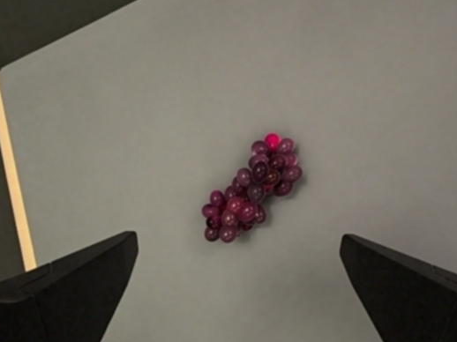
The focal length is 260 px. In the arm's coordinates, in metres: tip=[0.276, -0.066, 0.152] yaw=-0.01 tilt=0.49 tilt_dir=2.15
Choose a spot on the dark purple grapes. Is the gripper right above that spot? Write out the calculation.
Dark purple grapes: pixel (228, 224)
Going straight down, the gripper lands at: (276, 225)
Error right in the image ≈ -0.046 m
Error up in the image ≈ 0.003 m
Image right, in the arm's axes = (cos(yaw), sin(yaw)) = (cos(-0.01), sin(-0.01)) = (1.000, -0.010)
Image up, in the arm's axes = (-sin(yaw), cos(yaw)) = (0.010, 1.000)
Move = error right * image right + error up * image up = -0.046 * (1.000, -0.010) + 0.003 * (0.010, 1.000) = (-0.046, 0.003) m
Target = tip + move = (0.276, -0.066) + (-0.046, 0.003) = (0.230, -0.063) m
Distance to move = sqrt((-0.046)^2 + 0.003^2) = 0.046 m
Lined up (within 0.02 m)? 0.046 >= 0.02, so no
